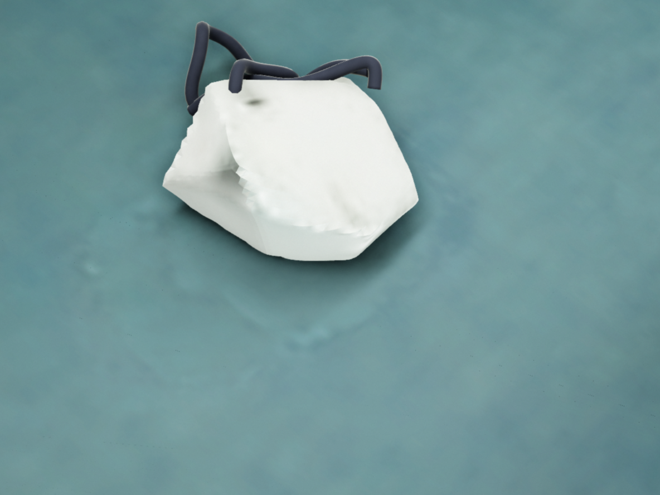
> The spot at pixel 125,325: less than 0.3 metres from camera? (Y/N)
N
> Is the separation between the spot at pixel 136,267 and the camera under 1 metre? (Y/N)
Y
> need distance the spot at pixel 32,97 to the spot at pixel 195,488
0.107 metres
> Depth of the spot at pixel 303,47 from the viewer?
0.541 metres
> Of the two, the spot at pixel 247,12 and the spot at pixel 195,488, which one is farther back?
the spot at pixel 247,12
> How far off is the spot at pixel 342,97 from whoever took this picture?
0.503 metres
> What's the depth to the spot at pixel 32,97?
0.530 metres
